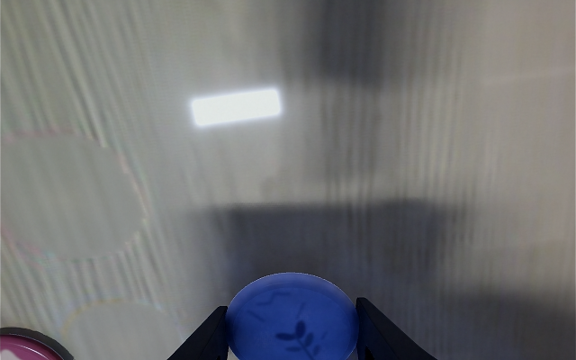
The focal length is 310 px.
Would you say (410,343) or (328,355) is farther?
(328,355)

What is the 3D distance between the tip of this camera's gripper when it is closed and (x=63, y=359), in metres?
0.110

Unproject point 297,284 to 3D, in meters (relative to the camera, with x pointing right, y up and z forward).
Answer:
(0.003, -0.032, 0.094)

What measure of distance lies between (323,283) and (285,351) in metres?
0.029

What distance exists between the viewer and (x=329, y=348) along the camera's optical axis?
0.338ft

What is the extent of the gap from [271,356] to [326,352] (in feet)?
0.060

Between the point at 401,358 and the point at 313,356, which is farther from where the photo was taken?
the point at 313,356

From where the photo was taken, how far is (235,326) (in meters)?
0.100

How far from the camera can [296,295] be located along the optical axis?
95 millimetres

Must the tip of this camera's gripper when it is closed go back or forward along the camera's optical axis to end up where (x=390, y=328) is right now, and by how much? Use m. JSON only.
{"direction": "back", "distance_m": 0.027}

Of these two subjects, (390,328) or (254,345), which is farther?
(254,345)

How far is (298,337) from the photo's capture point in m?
0.101

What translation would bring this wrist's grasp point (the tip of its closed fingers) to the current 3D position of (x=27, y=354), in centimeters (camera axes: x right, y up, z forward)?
(-11.1, -2.6, 2.3)

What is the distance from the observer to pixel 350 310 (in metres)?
0.098

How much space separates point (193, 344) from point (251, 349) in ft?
0.099

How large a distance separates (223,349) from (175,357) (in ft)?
0.095

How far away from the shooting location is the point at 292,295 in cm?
9.5

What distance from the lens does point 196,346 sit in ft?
0.257

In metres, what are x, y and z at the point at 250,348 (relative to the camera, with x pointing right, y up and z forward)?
(-0.012, -0.056, 0.103)

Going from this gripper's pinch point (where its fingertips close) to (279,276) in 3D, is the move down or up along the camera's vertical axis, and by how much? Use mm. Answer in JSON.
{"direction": "up", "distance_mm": 18}

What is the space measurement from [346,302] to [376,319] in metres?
0.012

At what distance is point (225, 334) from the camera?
102mm

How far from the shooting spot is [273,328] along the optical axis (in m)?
0.100

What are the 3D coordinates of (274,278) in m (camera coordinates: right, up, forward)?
(-0.004, -0.030, 0.095)

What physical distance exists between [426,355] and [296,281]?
0.126 ft
